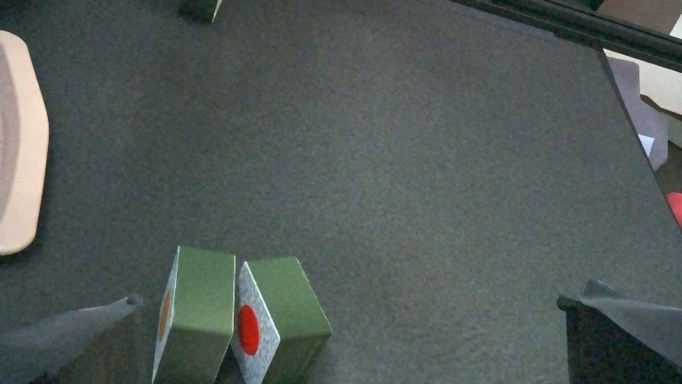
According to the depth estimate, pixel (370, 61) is 20.2 in from the camera.
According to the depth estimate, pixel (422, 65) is 20.9 in from the camera.
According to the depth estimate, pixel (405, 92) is 19.6 in from the camera.
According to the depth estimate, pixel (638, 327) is 3.2 in from the camera.
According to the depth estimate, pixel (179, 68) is 17.3 in from the camera.
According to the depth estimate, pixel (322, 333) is 11.3 in from the camera.
